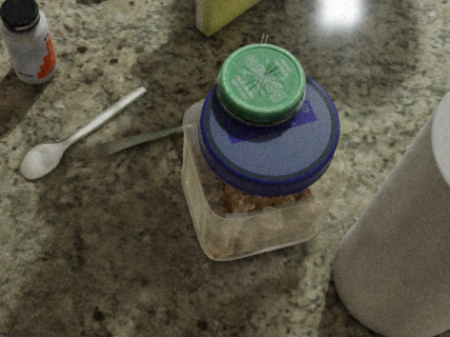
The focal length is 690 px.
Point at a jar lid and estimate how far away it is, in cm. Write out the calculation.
Pixel: (247, 88)
Opposite edges: (216, 85), (306, 85)
Apparent span = 306 - 216 = 90 px
Actual span: about 7.2 cm
Distance = focal length * actual span / apparent span = 690 * 7.2 / 90 = 55.2 cm
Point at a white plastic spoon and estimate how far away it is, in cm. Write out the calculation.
Pixel: (39, 167)
Opposite edges: (22, 174), (134, 90)
Apparent span = sqrt((134 - 22)^2 + (174 - 90)^2) = 140 px
Actual span: about 15.7 cm
Distance = focal length * actual span / apparent span = 690 * 15.7 / 140 = 77.4 cm
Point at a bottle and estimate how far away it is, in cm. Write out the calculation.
Pixel: (30, 66)
Opposite edges: (9, 55), (52, 43)
Apparent span = sqrt((52 - 9)^2 + (55 - 43)^2) = 45 px
Actual span: about 4.9 cm
Distance = focal length * actual span / apparent span = 690 * 4.9 / 45 = 75.1 cm
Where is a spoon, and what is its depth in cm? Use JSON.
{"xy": [132, 141], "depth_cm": 74.5}
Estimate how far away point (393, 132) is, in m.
0.748
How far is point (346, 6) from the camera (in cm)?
82.3
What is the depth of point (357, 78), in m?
0.779
